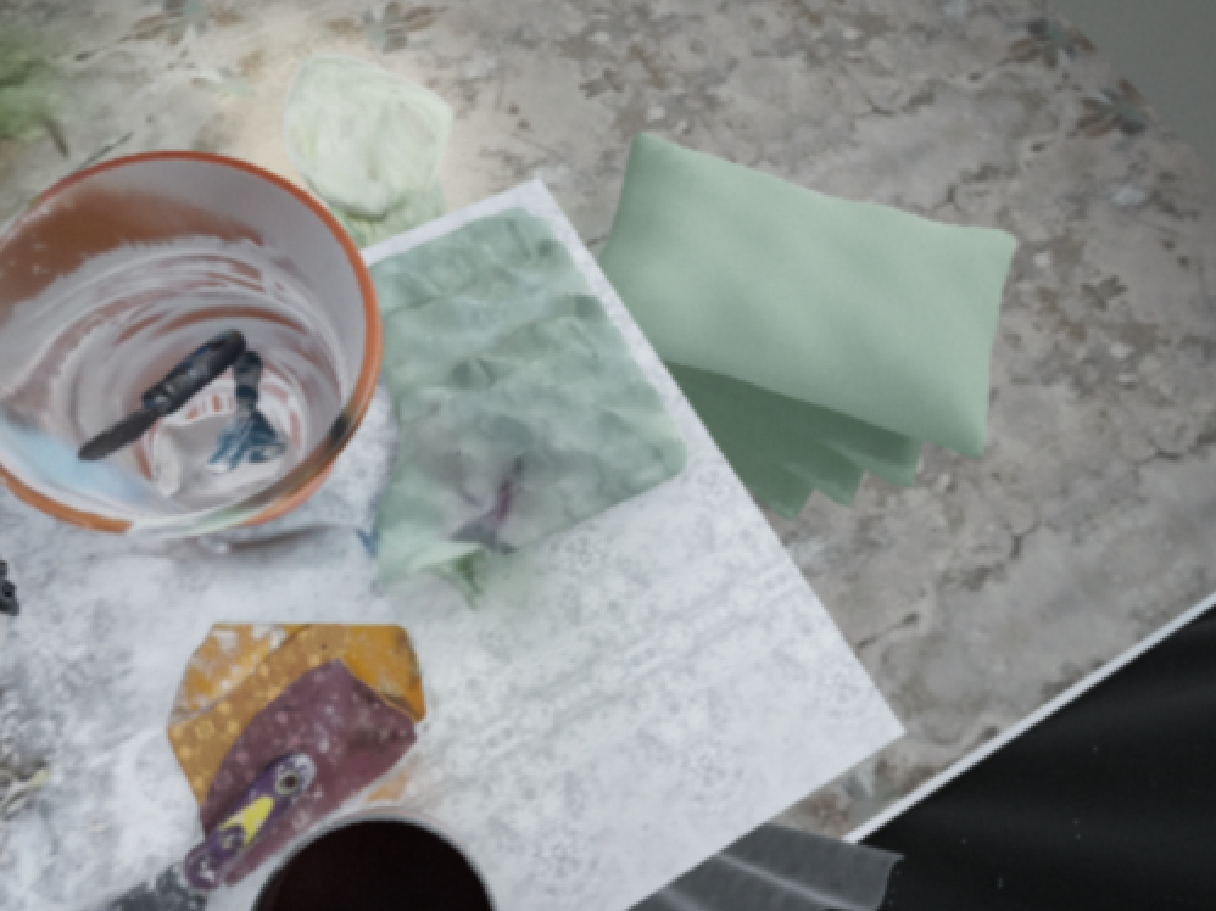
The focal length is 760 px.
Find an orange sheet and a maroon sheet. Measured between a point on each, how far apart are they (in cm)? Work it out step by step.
Orange sheet: pixel (196, 729), depth ≈ 60.9 cm
Maroon sheet: pixel (352, 731), depth ≈ 61.2 cm
Offset across the image ≈ 12.5 cm
Depth offset = 61.2 - 60.9 = 0.3 cm
Straight-line distance = √(offset across the image² + depth offset²) = √(12.5² + 0.3²) = 12.5 cm
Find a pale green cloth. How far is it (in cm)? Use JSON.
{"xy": [503, 410], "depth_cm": 67.7}
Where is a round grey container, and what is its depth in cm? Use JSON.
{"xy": [405, 890], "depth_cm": 58.1}
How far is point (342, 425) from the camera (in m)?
0.49
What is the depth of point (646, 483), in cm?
67.8
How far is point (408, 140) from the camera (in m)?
1.31
